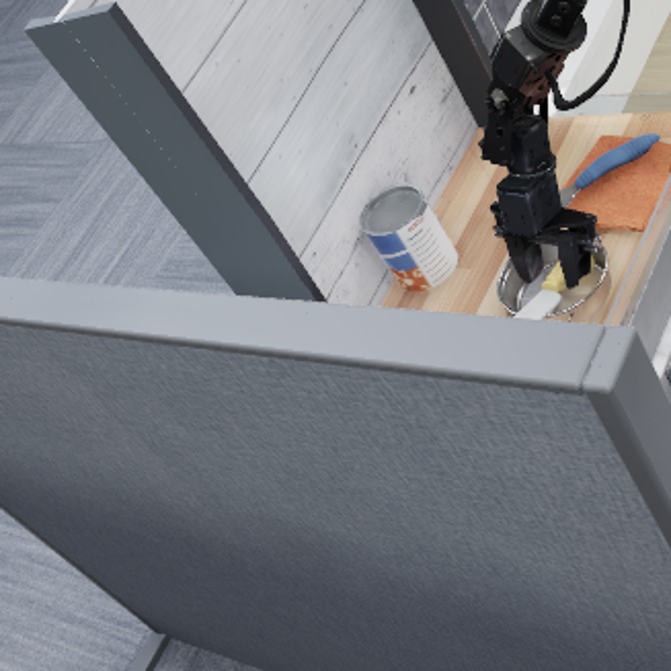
Which has the larger distance to the camera, the point at column 669, row 271 or the point at column 542, row 72?
Options: the point at column 669, row 271 | the point at column 542, row 72
=> the point at column 669, row 271
please estimate depth for the fork at column 602, row 169
Options: 61 cm | 105 cm
=> 105 cm
Could you check if the point at column 111, row 261 is closer to the camera than 530 cm?
Options: Yes | No
=> Yes
Is the camera closer to the point at column 483, row 204 than to the point at column 540, row 52?
Options: No | Yes
=> No
Tell me: the point at column 5, row 561 or the point at column 663, row 419, which is nearer the camera?
Options: the point at column 5, row 561 | the point at column 663, row 419
=> the point at column 663, row 419
Based on this photo, what's the distance between the fork at column 602, row 169 and the point at column 5, row 561?
Options: 144 cm | 268 cm
=> 144 cm
